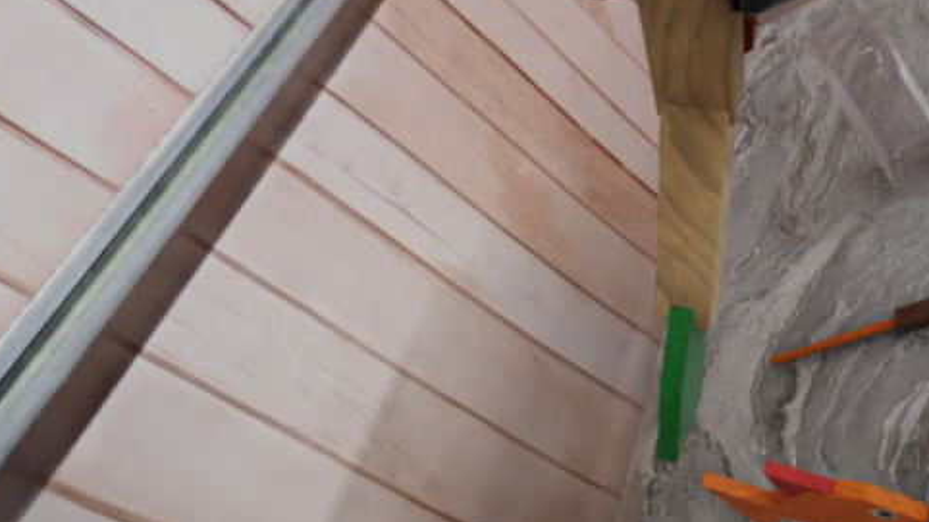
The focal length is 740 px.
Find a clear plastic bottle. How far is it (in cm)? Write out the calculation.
Position in the image: (845, 43)
Edge pixels: (848, 118), (913, 78)
Span in pixels = √((913 − 848)² + (118 − 78)²) = 76 px
Physical span ≈ 5.0 cm
Distance from the camera = focal length × physical span ÷ span in pixels = 740 × 5.0 ÷ 76 = 48.7 cm
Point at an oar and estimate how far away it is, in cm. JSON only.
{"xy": [696, 18], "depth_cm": 11.1}
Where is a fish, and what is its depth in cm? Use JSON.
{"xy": [812, 497], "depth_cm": 33.4}
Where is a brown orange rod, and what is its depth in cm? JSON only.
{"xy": [908, 318], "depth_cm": 45.1}
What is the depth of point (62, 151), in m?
0.39
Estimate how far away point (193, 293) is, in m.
0.42
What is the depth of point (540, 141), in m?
0.63
